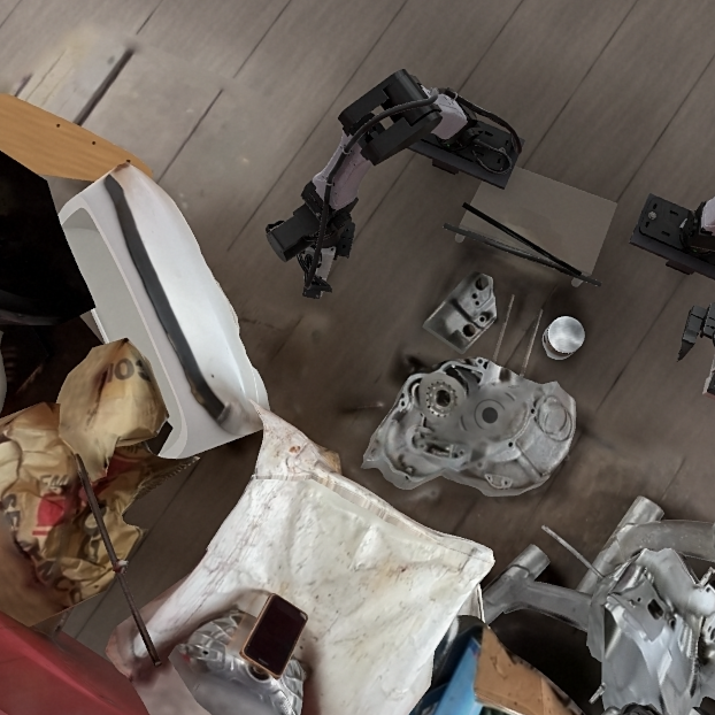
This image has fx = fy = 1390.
The camera sees the silver ribbed component located at (221,678) at a depth of 188 cm.
The point at (569,333) sits 241 cm from the camera.
The brown paper sack located at (18,492) sits 211 cm from the camera.
In the real scene, the grey metal casting located at (460,322) and the grey crankcase located at (460,431) are separated by 21 cm, point to point.
As far as I can tell, the black phone located at (271,638) is 197 cm from the camera.
The grey metal casting located at (460,322) has a depth from the camera of 245 cm.
